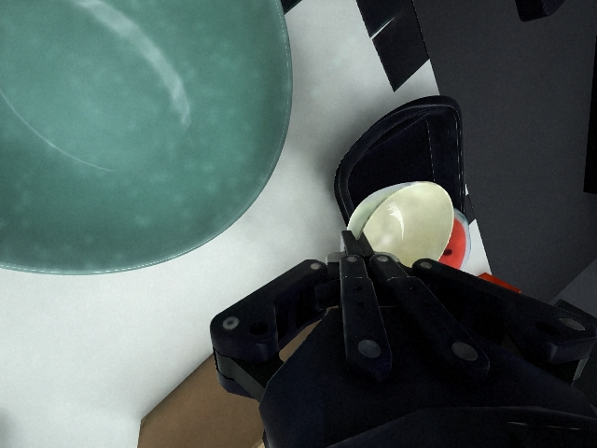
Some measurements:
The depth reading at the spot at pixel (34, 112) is 142 millimetres.
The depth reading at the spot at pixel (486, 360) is 67 millimetres.
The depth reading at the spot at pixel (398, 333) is 84 millimetres.
